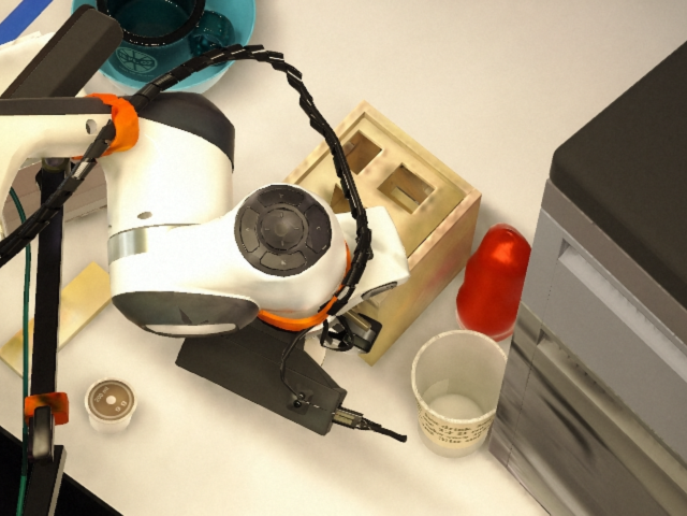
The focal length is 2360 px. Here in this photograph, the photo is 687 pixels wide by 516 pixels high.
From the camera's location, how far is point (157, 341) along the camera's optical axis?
7.114 feet

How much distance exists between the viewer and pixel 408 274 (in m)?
1.858

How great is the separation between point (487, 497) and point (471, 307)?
170 millimetres

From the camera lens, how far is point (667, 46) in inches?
91.34

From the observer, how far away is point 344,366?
216.2 centimetres

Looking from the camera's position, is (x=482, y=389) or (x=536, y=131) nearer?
(x=482, y=389)

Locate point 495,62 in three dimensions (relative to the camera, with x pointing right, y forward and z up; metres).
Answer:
(0.149, 2.307, 0.191)

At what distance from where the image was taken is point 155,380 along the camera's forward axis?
215.2cm

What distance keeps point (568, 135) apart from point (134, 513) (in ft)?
1.833

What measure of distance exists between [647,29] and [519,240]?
354mm

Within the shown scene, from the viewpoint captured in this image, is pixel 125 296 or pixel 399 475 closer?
pixel 125 296

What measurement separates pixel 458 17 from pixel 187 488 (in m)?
0.557

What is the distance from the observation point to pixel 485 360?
6.799 ft

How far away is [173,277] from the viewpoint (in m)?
1.734

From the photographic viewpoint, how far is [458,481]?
2115 millimetres

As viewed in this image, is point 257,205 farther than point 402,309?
No

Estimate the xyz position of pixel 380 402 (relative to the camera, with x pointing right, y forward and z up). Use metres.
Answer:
(0.034, 2.147, -0.132)

